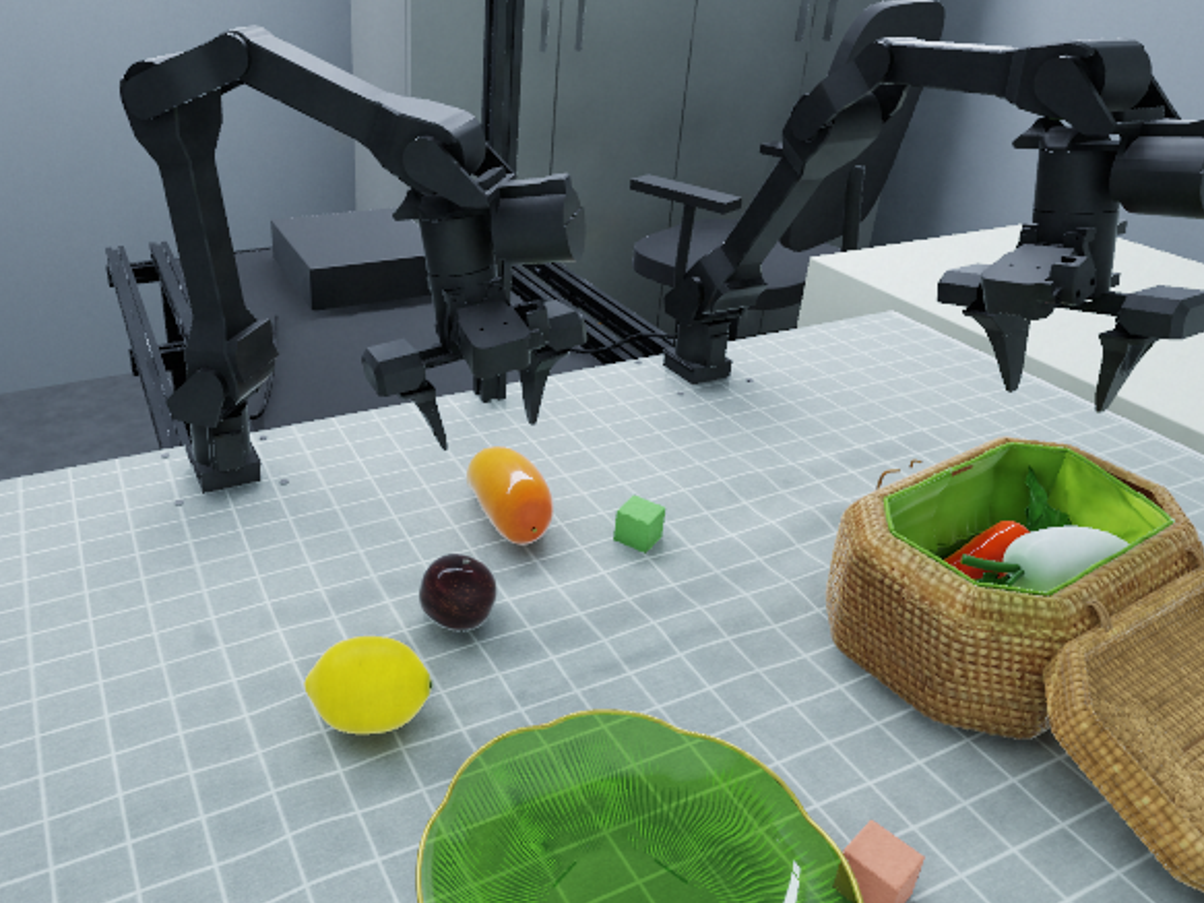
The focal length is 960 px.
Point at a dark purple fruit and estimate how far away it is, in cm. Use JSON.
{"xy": [455, 606], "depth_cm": 75.0}
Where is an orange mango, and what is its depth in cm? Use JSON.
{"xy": [521, 499], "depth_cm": 86.0}
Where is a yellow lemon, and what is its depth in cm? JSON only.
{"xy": [370, 668], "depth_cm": 65.4}
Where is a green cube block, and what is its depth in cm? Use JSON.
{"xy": [645, 519], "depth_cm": 86.7}
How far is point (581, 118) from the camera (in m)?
2.51
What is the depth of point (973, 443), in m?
1.07
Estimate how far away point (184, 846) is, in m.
0.60
